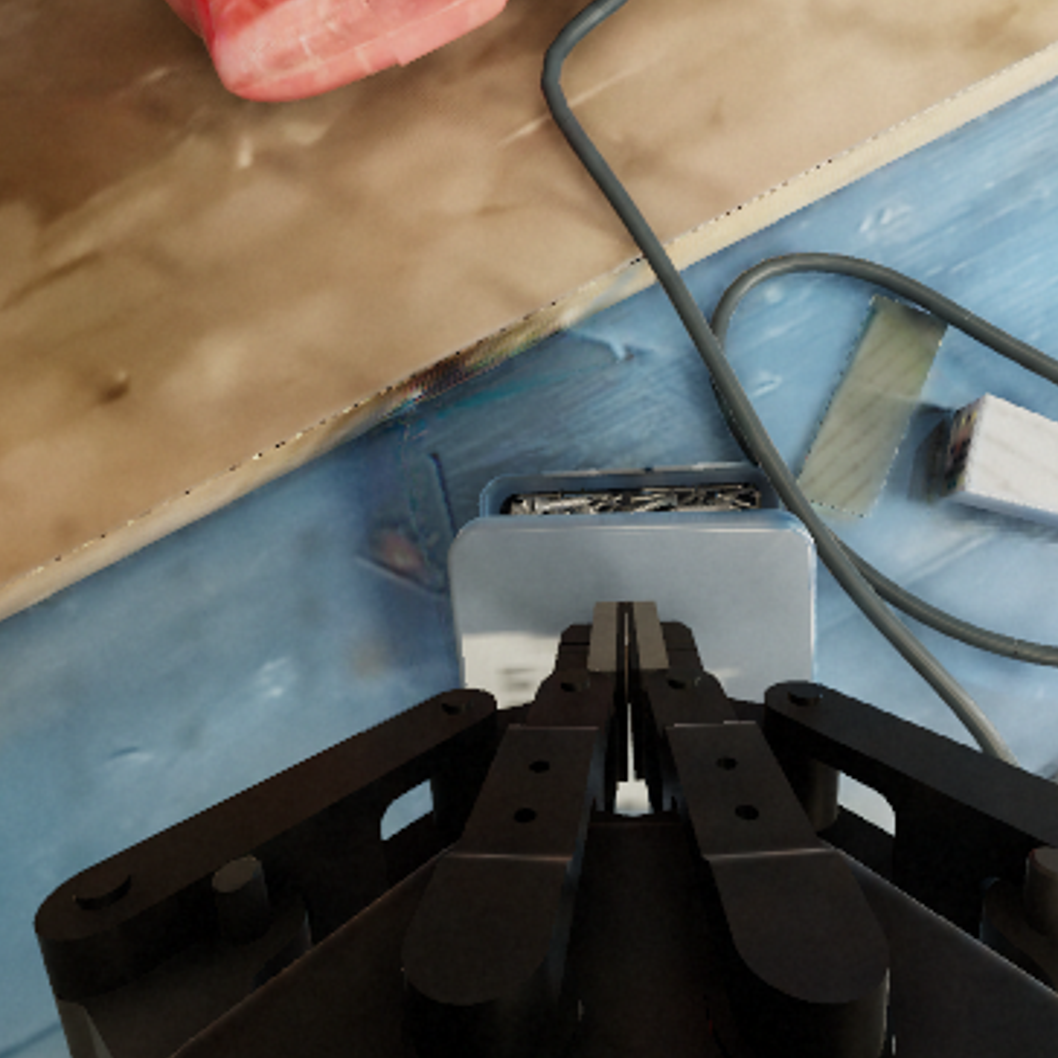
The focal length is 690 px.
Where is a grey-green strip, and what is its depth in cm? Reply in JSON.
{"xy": [847, 443], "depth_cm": 22.7}
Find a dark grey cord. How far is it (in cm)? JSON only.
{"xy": [748, 425], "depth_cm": 19.8}
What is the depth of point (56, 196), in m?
0.228
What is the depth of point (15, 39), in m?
0.235
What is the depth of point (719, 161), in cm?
21.7
